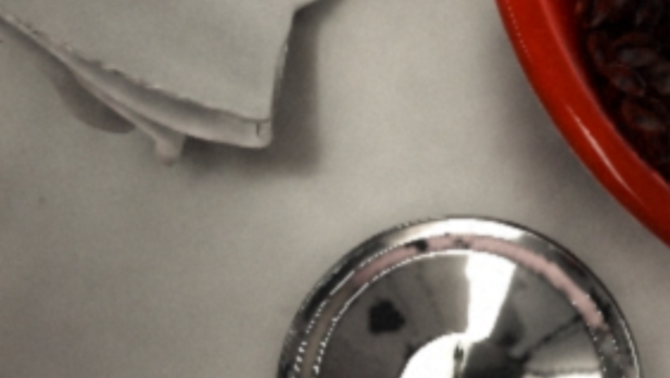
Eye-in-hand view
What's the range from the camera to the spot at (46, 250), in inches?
6.2 inches
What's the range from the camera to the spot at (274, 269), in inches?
5.4 inches
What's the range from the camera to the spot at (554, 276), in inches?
4.2 inches
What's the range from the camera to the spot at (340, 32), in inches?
5.6 inches
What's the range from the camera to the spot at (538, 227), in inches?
4.4 inches
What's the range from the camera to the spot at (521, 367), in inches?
4.1 inches
